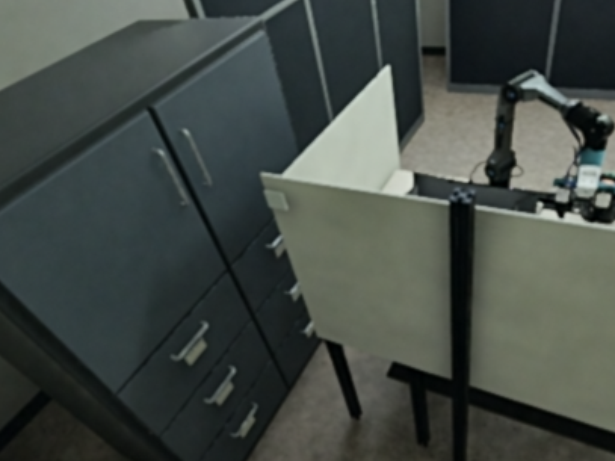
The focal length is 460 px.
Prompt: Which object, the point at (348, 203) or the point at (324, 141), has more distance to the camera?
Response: point at (324, 141)

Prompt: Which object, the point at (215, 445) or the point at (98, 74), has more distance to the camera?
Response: point at (215, 445)

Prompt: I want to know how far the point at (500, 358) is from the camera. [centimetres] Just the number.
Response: 111.6

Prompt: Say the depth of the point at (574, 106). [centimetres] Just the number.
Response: 116.6

